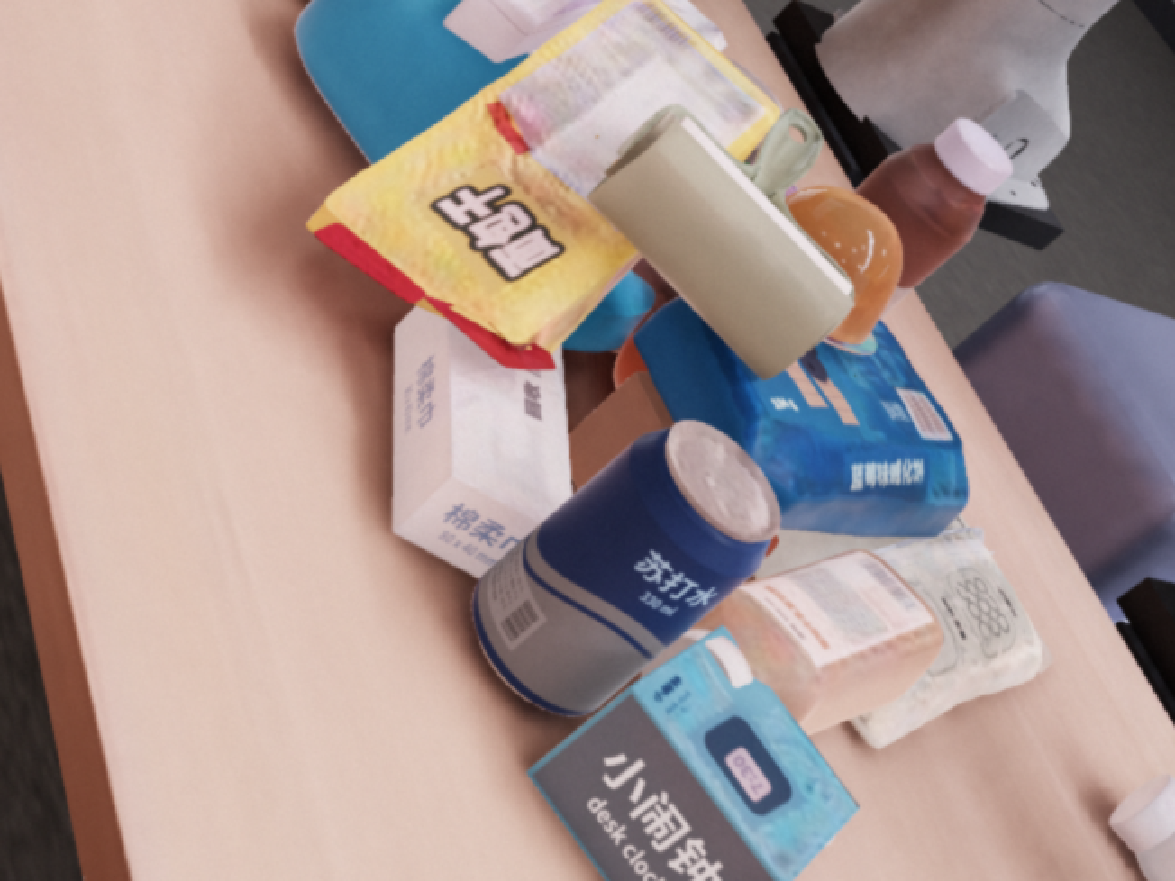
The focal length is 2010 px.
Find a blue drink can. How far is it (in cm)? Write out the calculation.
Location: (646, 566)
Edges: (499, 677), (750, 457)
Size in the image = sqrt((750 - 499)^2 + (677 - 457)^2) = 334 px
Physical size: about 12.7 cm
Depth = focal length * physical size / size in the image = 2010 * 12.7 / 334 = 76.4 cm
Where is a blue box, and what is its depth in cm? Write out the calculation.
Location: (716, 748)
Edges: (596, 870), (795, 720)
Size in the image = sqrt((795 - 596)^2 + (870 - 720)^2) = 249 px
Physical size: about 9.6 cm
Depth = focal length * physical size / size in the image = 2010 * 9.6 / 249 = 77.5 cm
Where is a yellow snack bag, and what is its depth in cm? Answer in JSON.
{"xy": [487, 231], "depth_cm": 84.6}
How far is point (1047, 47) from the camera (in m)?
1.359
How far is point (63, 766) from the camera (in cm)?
65.2
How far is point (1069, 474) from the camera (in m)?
1.326
